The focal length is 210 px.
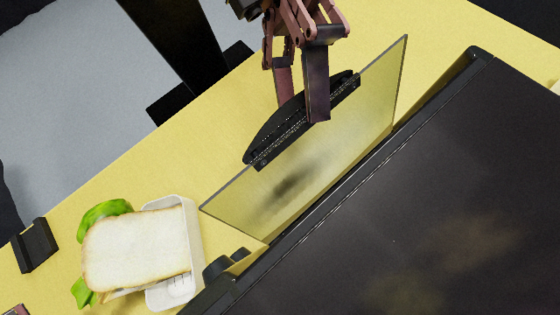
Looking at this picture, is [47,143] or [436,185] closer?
[436,185]

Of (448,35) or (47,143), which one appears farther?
(47,143)

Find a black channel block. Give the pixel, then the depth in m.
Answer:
[24, 247], 0.380 m

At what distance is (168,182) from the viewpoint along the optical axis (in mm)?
397

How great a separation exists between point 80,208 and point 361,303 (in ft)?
1.675

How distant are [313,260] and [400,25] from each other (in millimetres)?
534

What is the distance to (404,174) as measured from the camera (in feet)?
0.527

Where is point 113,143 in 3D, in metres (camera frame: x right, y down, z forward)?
(-1.051, -0.091, 1.303)

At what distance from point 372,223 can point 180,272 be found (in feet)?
0.959

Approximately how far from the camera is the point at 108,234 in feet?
0.886

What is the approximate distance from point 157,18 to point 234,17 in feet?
4.391

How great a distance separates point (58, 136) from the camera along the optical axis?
135.8 cm

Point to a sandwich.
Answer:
(145, 252)

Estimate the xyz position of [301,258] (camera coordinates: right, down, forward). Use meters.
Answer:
(0.016, 0.074, 0.151)

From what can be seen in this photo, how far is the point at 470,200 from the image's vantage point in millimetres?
150

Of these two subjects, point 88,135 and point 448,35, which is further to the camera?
point 88,135

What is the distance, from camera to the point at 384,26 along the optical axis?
46.0 cm

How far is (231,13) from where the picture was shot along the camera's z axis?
1546 mm

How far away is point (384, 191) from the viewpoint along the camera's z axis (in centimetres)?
15.9
